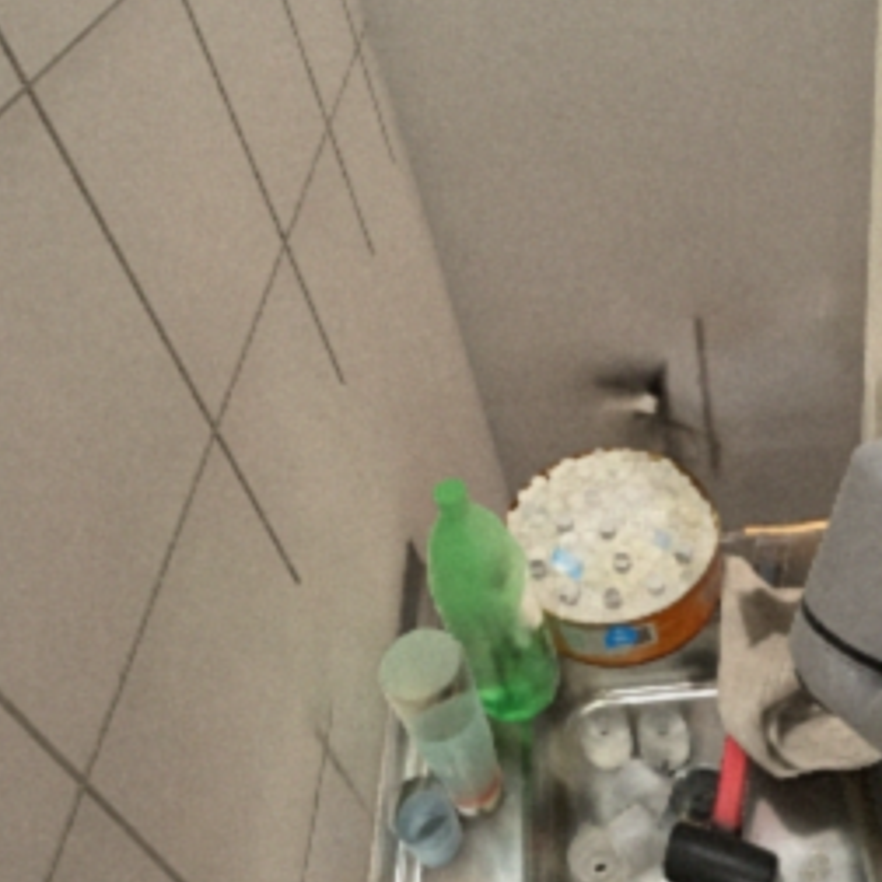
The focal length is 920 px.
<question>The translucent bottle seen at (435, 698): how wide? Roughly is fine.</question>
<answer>~0.06 m.</answer>
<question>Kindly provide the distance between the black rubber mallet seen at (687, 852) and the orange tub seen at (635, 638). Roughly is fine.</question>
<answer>~0.19 m.</answer>
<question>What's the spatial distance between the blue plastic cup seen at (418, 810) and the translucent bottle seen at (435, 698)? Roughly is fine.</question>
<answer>~0.20 m.</answer>
